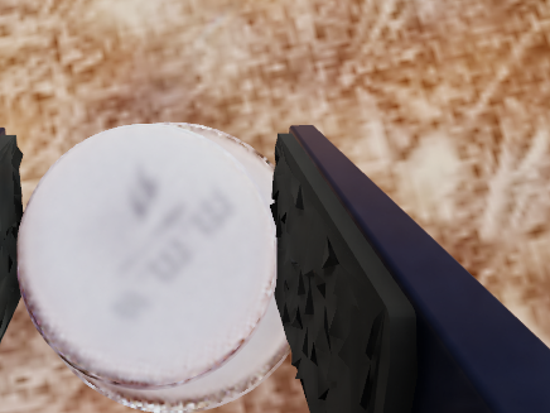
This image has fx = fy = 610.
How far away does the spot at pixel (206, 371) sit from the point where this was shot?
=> 9 cm.
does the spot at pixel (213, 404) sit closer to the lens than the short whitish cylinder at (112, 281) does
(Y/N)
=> N.
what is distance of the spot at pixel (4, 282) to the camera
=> About 8 cm.
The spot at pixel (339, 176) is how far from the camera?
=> Depth: 7 cm.
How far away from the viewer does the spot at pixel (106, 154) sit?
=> Roughly 9 cm.
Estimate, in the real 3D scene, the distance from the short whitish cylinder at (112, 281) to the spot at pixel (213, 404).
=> It's about 3 cm.
